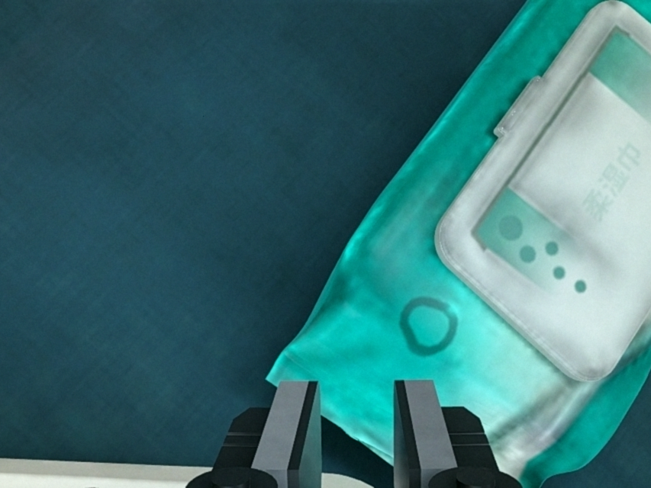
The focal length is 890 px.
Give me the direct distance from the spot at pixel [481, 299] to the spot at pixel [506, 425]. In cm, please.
4
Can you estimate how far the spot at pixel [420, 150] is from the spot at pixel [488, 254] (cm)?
4
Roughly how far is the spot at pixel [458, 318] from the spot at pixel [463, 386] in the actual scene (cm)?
2
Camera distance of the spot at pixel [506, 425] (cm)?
25
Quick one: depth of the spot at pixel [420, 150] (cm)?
26
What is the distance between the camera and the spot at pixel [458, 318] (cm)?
25
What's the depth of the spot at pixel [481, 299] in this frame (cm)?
25
